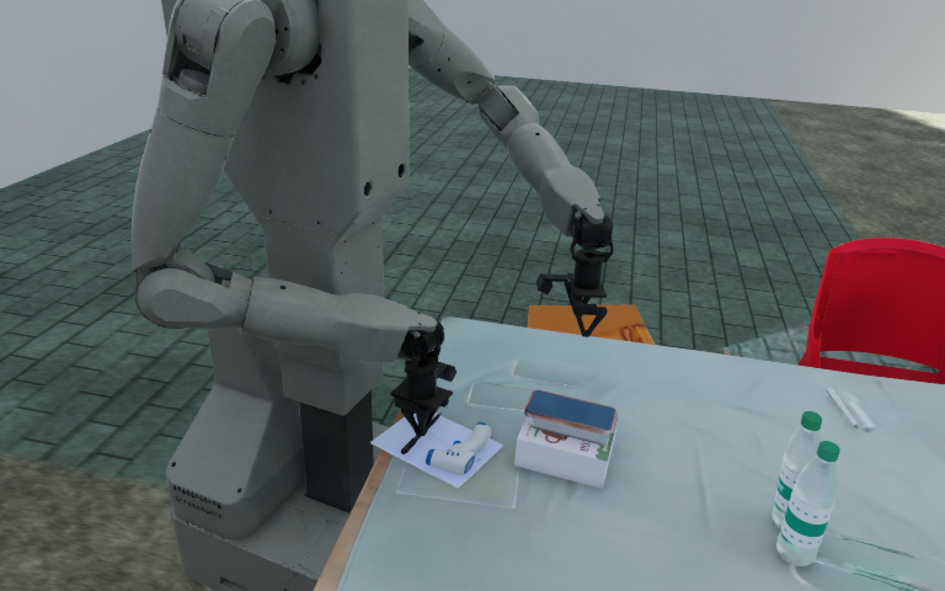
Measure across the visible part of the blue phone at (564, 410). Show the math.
Physical size ≈ 17.1 cm
Edge pixels: (527, 402), (616, 422)
Size in the image = √((616 - 527)² + (422 - 402)²) = 91 px
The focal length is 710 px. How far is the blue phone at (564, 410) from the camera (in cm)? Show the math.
Distance from the camera = focal length · physical size / size in the image = 710 · 17.1 / 91 = 133.4 cm
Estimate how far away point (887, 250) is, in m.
2.11
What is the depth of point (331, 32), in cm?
109.9
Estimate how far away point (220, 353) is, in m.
1.60
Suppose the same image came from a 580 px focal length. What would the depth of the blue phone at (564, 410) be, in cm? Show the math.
Distance from the camera = focal length · physical size / size in the image = 580 · 17.1 / 91 = 109.0 cm
